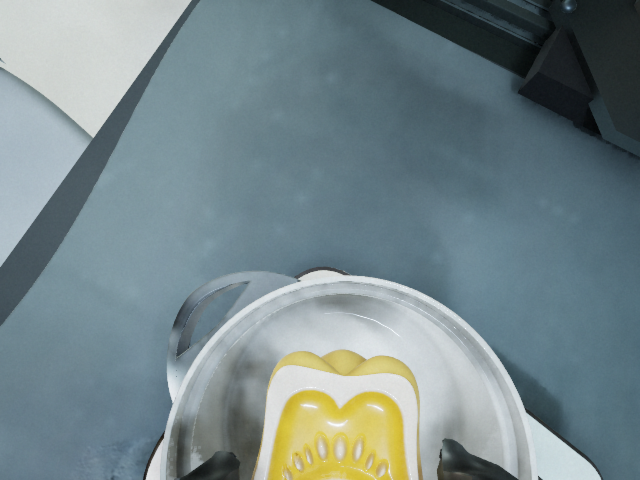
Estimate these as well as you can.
Q: distance from camera to the point at (x=95, y=286), in millimetres? Write numbers in words.
A: Two hundred nine millimetres.
Q: Could you estimate how far the point at (x=568, y=295) is from the camera, in millimetres? Write numbers in words.
A: Two hundred seven millimetres.
Q: Relative to the camera, is the point at (x=84, y=383) nearer than the point at (x=213, y=285)? Return a boolean.
A: False
Q: Are the camera and the point at (x=377, y=240) more than 100 millimetres apart? Return a boolean.
A: True
Q: How far are the point at (x=139, y=345) and the point at (x=84, y=383) from each other, in millimetres? Write numbers in words.
A: Thirty-seven millimetres.
Q: How far is the point at (x=591, y=267) from me, looking through this camera, in millimetres? Write numbers in words.
A: Two hundred ten millimetres.
